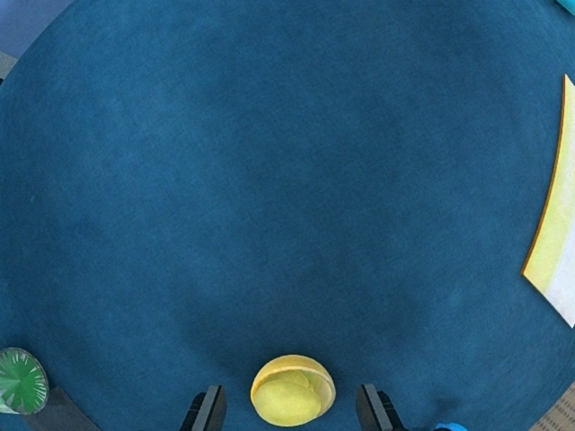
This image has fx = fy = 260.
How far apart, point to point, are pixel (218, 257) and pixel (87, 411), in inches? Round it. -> ~9 inches
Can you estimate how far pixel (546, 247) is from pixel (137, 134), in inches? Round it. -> ~12 inches
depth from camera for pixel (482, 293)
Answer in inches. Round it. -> ~5 inches
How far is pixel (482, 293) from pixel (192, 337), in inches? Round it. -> ~8 inches
